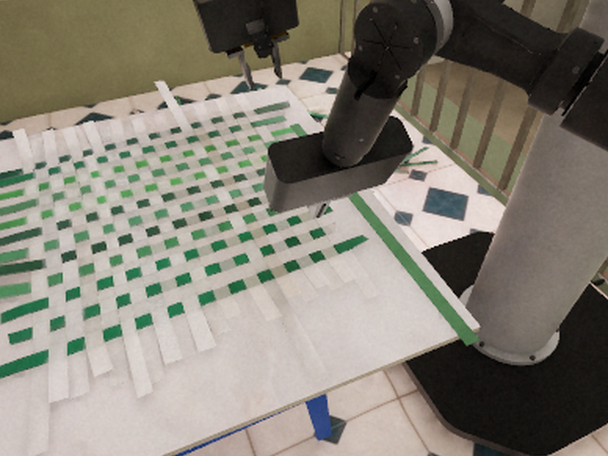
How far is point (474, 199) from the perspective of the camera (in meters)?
1.352

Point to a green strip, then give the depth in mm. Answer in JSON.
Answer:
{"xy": [458, 322], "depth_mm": 486}

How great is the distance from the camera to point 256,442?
856 mm

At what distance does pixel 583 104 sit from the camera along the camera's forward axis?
0.887 feet

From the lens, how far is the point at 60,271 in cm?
54.2

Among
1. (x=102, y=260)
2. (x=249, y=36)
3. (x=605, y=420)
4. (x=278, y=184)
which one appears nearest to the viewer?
(x=278, y=184)

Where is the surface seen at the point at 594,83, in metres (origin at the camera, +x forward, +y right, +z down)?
(0.264, 0.171, -0.085)

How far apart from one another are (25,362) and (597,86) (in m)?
0.537

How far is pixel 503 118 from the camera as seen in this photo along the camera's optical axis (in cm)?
196.4

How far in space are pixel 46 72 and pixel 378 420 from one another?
1630mm

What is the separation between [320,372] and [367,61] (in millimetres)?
290

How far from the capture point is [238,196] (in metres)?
0.638

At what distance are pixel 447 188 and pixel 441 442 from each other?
0.780 meters

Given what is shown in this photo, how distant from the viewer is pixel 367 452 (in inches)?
33.09

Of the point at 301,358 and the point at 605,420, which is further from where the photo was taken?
the point at 605,420

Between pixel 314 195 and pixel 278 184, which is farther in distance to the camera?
pixel 314 195

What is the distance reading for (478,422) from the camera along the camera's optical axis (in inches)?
32.61

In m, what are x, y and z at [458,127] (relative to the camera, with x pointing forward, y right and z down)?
(1.470, 0.505, -0.327)
